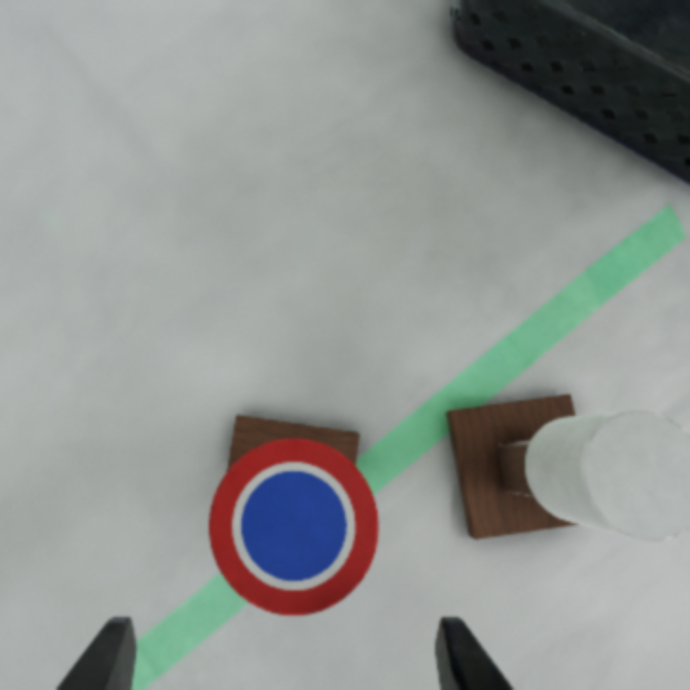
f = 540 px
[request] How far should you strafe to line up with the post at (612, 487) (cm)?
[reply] right by 10.1 centimeters
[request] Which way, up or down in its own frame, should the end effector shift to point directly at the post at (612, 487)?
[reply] down
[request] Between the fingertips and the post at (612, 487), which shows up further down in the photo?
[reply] the fingertips
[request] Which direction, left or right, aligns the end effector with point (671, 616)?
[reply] right
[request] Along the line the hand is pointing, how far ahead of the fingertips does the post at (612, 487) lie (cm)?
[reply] 5.7 centimeters
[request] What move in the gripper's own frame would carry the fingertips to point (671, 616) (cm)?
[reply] right by 17.8 centimeters, down by 12.6 centimeters and forward by 9.0 centimeters
